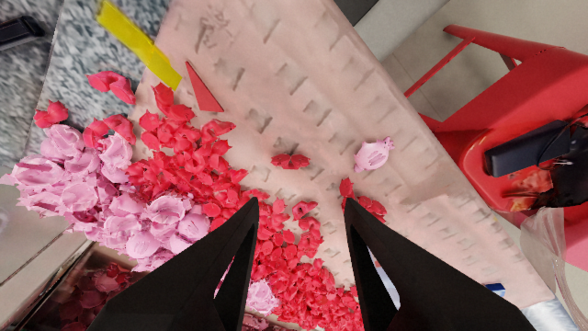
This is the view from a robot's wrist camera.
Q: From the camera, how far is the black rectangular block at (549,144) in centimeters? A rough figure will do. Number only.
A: 39
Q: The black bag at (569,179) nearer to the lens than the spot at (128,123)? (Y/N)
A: N
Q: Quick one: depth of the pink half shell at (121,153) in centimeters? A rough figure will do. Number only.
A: 19
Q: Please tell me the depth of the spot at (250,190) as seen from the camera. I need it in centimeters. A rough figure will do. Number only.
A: 20
